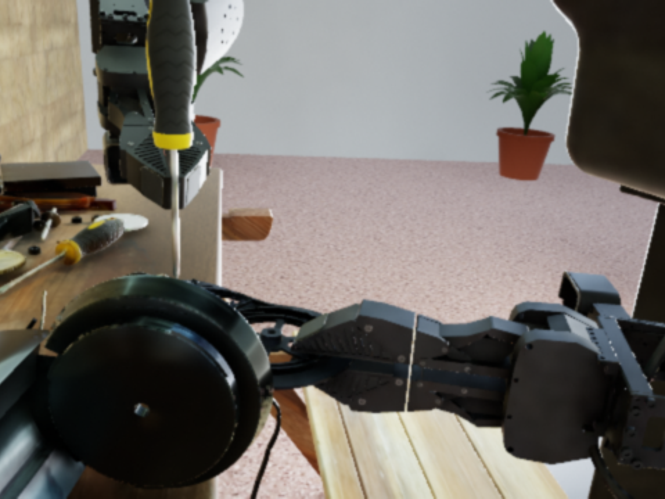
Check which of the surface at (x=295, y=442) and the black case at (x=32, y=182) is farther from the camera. surface at (x=295, y=442)
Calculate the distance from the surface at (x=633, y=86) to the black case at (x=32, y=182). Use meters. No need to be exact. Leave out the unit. 0.72
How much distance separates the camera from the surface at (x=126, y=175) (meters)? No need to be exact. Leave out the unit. 0.47
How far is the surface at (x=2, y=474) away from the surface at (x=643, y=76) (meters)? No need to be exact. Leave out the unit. 0.56
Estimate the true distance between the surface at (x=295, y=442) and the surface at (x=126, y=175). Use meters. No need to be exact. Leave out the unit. 1.05
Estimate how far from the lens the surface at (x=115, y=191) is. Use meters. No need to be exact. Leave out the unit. 0.97
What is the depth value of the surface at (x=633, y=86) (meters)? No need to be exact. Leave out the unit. 0.57
